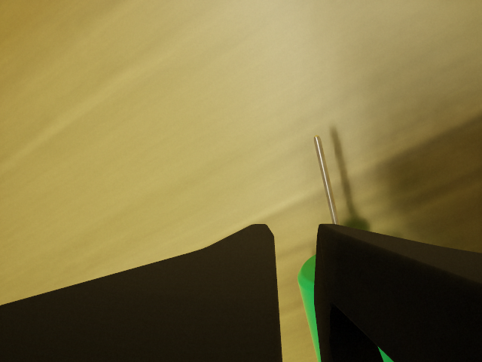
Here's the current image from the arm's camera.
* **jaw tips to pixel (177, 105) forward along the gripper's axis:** 9.3 cm
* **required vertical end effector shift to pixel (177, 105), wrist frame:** Up: 0.5 cm
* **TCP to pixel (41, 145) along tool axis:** 10.7 cm
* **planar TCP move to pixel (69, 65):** Left: 6.6 cm and up: 1.6 cm
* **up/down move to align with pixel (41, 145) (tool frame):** Down: 1.3 cm
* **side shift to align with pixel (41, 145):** Left: 8.0 cm
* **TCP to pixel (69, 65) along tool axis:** 10.4 cm
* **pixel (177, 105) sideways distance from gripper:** Left: 2.9 cm
